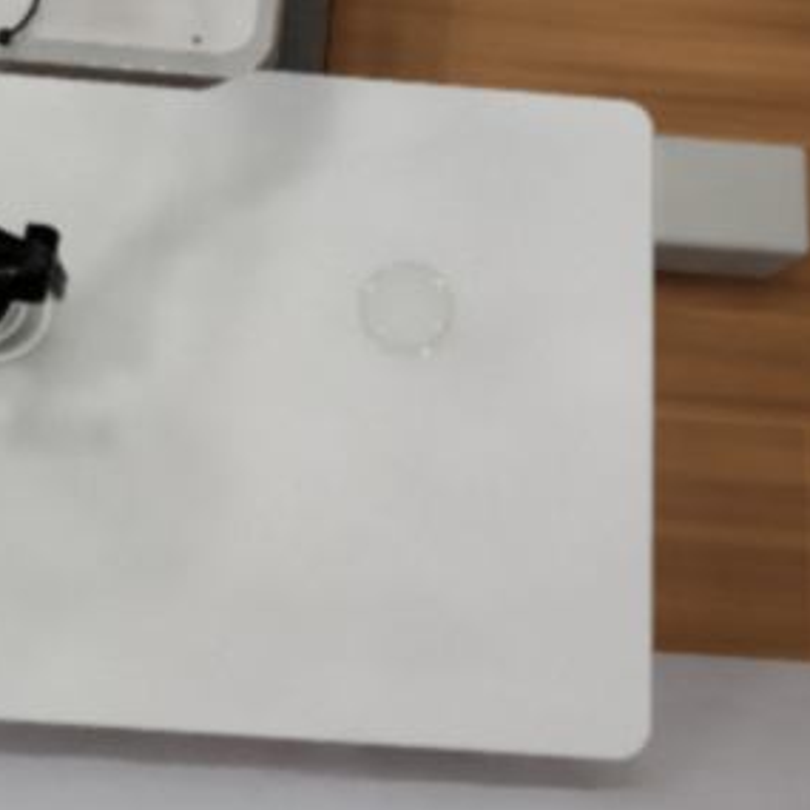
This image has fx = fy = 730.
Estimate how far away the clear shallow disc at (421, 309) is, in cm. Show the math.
Actual size ≈ 8.9 cm
Endpoints: (358, 309), (457, 309)
Size in pixels = 457 − 358 = 99 px
Depth = focal length × actual size ÷ size in pixels = 730 × 8.9 ÷ 99 = 65.6 cm
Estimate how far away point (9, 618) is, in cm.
60.6
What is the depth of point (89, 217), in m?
0.673
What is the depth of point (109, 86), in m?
0.698
